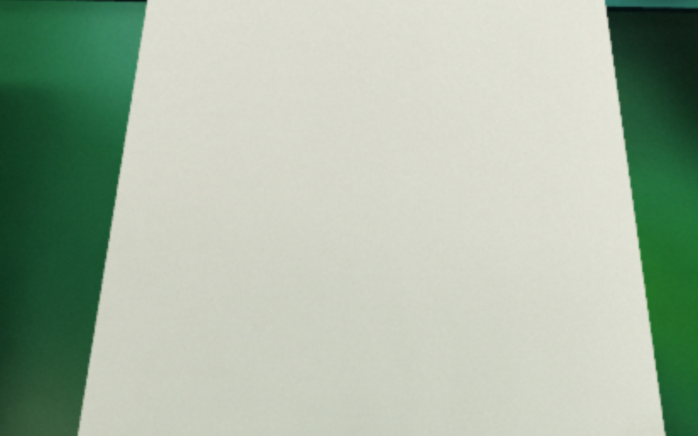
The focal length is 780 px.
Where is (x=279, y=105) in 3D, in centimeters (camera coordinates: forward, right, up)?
(13.3, -1.1, 1.9)

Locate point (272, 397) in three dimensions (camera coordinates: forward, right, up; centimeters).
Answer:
(11.2, -1.1, -2.6)

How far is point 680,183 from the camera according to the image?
46.8 centimetres

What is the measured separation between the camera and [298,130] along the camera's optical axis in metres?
0.130

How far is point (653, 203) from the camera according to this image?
46.4 centimetres

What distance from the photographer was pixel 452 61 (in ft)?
0.433

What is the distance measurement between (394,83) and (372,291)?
3.7 centimetres

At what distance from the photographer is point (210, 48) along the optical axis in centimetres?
14.0

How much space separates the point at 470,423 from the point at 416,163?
0.138 feet

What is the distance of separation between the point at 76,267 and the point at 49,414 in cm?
8.6

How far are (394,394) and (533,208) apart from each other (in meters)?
0.036

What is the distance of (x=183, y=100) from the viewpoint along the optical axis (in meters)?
0.136

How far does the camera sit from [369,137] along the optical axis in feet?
0.419

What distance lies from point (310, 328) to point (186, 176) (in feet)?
0.111

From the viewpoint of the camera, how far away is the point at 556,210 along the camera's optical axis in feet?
0.387

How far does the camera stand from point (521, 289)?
113 millimetres

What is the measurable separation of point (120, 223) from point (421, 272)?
4.9cm

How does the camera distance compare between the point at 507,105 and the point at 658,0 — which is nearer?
the point at 507,105

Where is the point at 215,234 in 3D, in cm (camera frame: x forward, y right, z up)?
(12.4, -2.1, -0.3)
